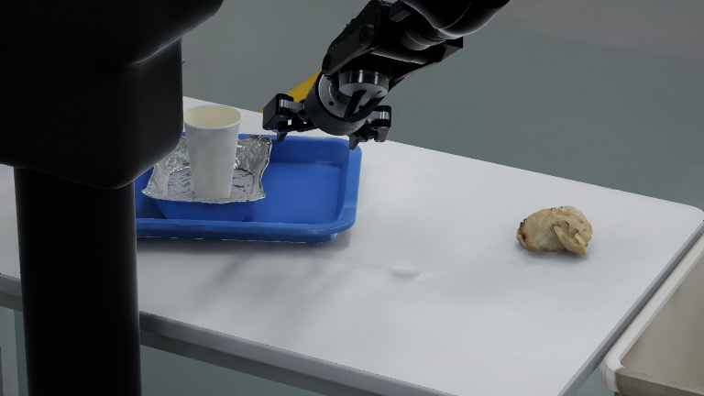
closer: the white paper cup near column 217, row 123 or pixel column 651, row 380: Pixel column 651, row 380.
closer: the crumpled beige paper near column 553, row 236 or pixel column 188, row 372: The crumpled beige paper near column 553, row 236.
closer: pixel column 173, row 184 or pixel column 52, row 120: Pixel column 52, row 120.
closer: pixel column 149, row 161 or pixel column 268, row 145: Pixel column 149, row 161.
